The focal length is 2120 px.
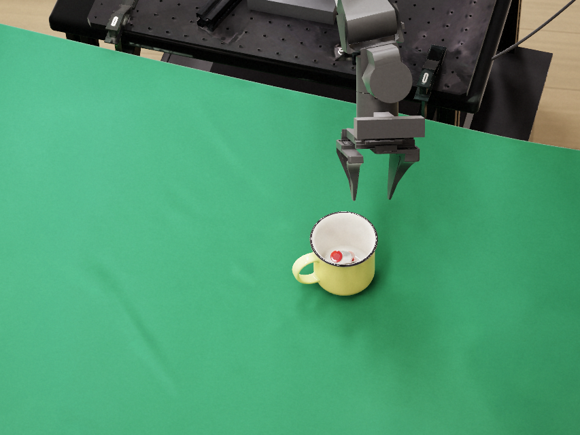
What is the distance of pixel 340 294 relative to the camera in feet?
9.859

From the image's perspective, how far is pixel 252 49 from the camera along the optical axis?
3.299 meters

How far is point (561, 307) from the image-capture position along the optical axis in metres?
2.987

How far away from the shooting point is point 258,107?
3.226 metres

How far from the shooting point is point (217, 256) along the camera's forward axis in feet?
10.053

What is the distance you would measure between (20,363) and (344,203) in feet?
1.743

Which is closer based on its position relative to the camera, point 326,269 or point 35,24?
point 326,269

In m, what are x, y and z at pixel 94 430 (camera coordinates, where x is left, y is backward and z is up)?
(0.268, -2.895, -0.292)

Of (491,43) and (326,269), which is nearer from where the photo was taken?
(326,269)

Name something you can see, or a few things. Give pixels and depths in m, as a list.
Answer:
- yellow mug [359,239]: 3.027 m

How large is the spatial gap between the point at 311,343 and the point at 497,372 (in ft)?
0.863

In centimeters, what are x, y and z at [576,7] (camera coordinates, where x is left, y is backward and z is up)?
(-58.1, -428.8, 42.6)

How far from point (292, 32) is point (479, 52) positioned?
294 millimetres

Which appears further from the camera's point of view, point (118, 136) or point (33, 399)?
point (118, 136)

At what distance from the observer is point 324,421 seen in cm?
289.4

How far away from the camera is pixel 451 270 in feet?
9.965

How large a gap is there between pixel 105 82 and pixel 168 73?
0.320 ft

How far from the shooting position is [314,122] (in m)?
3.205
